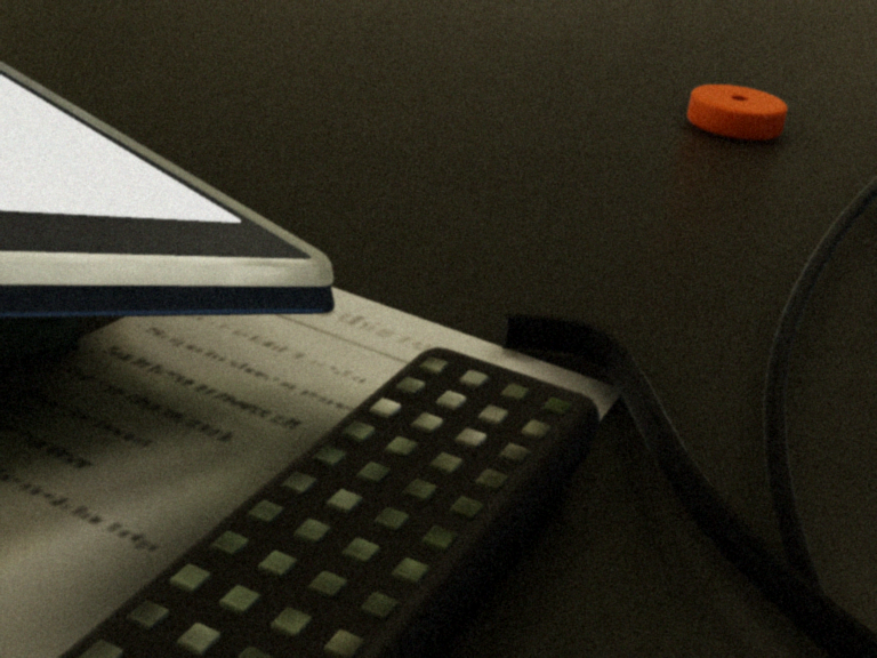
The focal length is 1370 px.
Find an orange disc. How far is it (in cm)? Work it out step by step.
Position in the image: (746, 122)
Edges: (689, 102), (784, 121)
Size in pixels = √((784 - 689)² + (121 - 102)²) = 97 px
Physical size ≈ 3.6 cm
Distance = focal length × physical size / size in pixels = 1370 × 3.6 / 97 = 50.8 cm
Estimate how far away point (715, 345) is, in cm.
34.7
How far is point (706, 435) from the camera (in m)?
0.305
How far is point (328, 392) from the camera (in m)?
0.301
